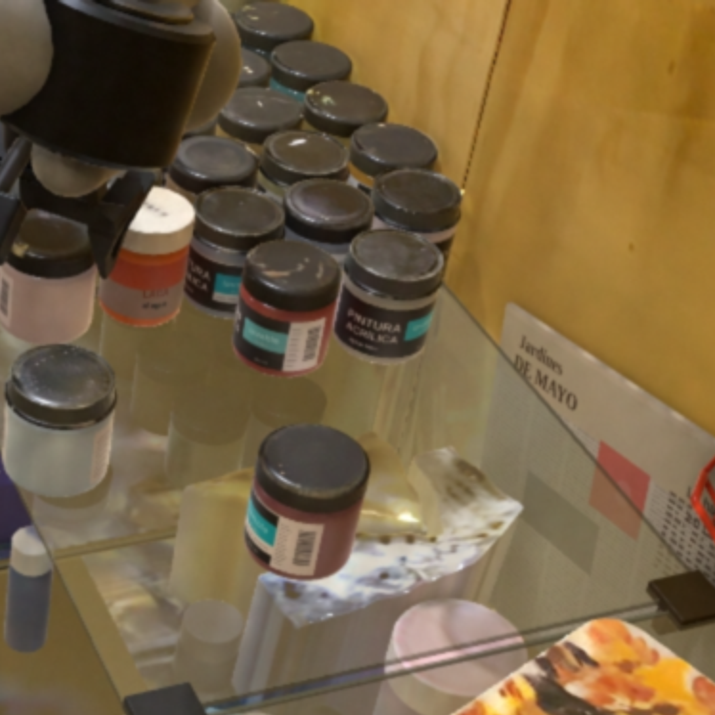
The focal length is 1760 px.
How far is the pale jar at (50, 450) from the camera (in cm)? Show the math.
Actual span ≈ 6.8 cm
Opposite edges: (2, 447), (108, 455)
Span in pixels = √((108 - 2)² + (455 - 447)²) = 106 px
Distance = focal length × actual span / span in pixels = 1760 × 6.8 / 106 = 112.9 cm
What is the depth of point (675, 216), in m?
1.122
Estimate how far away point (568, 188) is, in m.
1.225
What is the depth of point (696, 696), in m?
1.026
